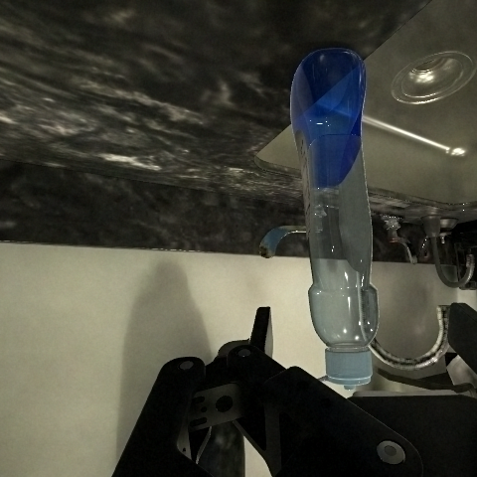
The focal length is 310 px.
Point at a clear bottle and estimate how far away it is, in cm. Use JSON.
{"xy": [336, 185], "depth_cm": 20.1}
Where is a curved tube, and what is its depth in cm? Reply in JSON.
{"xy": [377, 350], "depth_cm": 54.2}
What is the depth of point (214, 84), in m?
0.261
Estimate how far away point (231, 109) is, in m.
0.296
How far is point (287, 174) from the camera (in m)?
0.458
